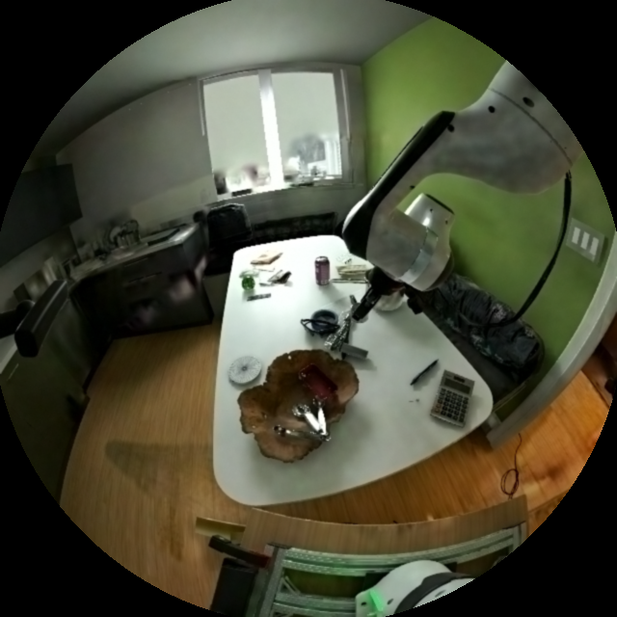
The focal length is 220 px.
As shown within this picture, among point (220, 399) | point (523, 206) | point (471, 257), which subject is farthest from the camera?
point (471, 257)

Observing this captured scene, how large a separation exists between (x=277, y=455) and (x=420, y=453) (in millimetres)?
311

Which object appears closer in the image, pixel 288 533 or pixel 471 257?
pixel 288 533

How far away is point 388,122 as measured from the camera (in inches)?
52.50

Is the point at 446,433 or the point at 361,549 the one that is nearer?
the point at 361,549

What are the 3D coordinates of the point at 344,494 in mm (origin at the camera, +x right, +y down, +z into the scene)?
(179, 919, 801)

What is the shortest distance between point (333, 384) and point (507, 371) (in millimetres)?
890

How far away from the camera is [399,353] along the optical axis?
618mm

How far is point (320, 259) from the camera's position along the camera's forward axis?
3.048 ft

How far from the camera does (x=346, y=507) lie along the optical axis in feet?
2.424

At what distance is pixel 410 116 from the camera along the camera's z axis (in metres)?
1.059

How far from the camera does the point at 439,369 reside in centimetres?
54.5

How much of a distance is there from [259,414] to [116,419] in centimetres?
165.0

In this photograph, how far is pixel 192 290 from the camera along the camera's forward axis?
1.719 meters

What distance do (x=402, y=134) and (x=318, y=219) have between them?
1146mm

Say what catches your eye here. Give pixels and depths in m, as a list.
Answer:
- tray (271,399): 0.503 m
- grey calculator (456,393): 0.452 m
- toy cart (324,387): 0.500 m
- white round coaster (247,363): 0.621 m

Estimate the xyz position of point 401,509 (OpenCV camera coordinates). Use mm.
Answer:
(455, 982, 678)

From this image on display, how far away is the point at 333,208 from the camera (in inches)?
85.35
